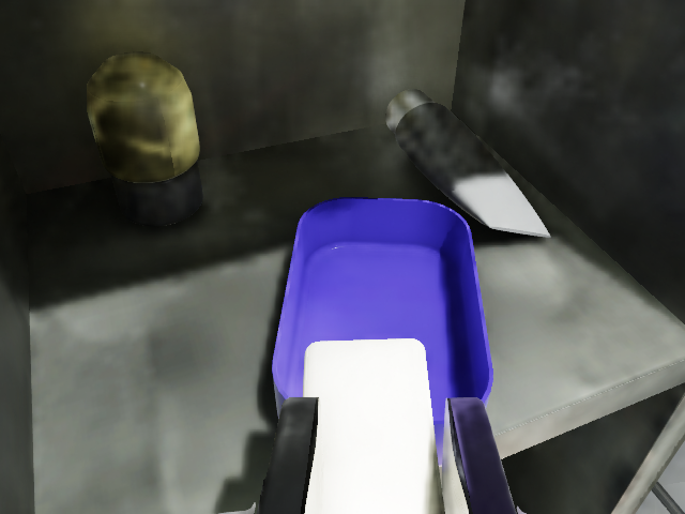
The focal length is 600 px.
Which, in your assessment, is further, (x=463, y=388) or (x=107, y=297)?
(x=107, y=297)

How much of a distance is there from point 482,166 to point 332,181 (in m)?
0.075

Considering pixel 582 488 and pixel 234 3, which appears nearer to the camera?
pixel 234 3

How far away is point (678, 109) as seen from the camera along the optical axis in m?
0.211

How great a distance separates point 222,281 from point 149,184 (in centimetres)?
5.3

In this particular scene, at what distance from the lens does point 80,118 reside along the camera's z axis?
0.284m

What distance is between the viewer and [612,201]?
0.253 m

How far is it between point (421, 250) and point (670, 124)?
0.107 m

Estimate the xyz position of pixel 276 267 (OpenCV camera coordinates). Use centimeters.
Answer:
(-2.8, 0.4, 25.8)

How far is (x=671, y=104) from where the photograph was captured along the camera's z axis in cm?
21.3

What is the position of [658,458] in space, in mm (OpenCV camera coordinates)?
(151, 97, 283)

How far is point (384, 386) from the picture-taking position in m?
0.119

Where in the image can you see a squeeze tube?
[477,170]

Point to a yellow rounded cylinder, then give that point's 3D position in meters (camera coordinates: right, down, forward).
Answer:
[132, 120], at (-0.082, -0.053, 0.238)

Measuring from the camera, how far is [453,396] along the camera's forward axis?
205mm

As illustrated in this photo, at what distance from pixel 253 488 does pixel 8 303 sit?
107 millimetres

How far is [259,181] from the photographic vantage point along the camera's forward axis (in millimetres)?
306

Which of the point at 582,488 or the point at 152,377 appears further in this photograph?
the point at 582,488

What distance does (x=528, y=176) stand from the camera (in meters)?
0.305
